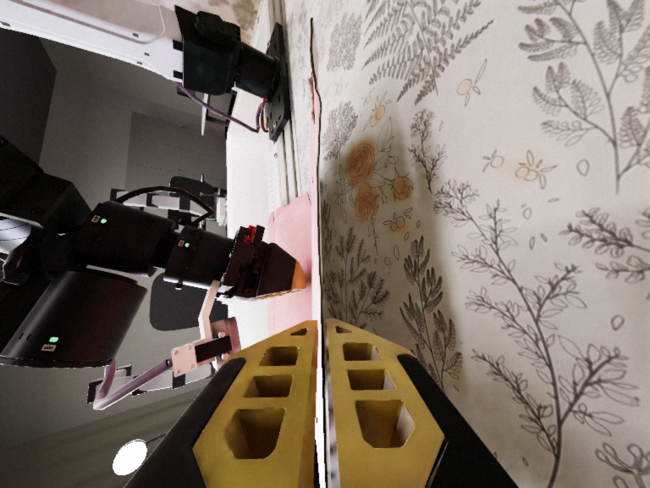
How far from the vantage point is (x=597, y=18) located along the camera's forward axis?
0.274 feet

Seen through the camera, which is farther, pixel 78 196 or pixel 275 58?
pixel 275 58

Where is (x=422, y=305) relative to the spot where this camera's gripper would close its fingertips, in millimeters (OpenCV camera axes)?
(68, 5, 48)

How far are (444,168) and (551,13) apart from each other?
7.3cm

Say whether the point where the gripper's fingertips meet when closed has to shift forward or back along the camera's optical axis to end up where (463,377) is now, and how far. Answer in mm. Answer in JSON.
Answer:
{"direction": "forward", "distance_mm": 27}

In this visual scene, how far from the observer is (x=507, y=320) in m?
0.104

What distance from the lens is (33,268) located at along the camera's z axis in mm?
146

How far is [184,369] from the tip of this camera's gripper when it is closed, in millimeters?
138

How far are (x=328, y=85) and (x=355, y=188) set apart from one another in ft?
0.465

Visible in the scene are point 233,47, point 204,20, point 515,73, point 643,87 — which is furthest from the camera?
point 233,47

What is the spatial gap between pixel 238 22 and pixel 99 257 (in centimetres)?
69.9

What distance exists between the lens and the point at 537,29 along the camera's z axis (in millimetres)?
98

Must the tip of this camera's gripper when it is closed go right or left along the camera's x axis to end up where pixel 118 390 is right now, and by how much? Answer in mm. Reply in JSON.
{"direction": "left", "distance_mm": 151}

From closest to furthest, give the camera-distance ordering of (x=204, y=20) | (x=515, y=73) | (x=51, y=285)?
(x=515, y=73) → (x=51, y=285) → (x=204, y=20)

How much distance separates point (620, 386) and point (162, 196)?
994 mm

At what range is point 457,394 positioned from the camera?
0.122m

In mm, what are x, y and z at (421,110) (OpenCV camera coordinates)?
(68, -94, 146)

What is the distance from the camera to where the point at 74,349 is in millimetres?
135

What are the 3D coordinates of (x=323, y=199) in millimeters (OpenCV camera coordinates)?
(-2, -53, 246)

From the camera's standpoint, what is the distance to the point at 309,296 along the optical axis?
263mm

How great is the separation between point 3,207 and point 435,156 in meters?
0.275

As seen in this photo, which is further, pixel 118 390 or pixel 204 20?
pixel 204 20

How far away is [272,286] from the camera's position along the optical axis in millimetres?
216

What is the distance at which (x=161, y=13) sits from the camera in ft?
0.836

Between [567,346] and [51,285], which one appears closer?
[567,346]

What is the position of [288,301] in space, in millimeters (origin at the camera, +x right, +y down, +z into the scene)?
(-56, 87, 315)

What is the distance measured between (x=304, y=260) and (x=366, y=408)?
23.5cm
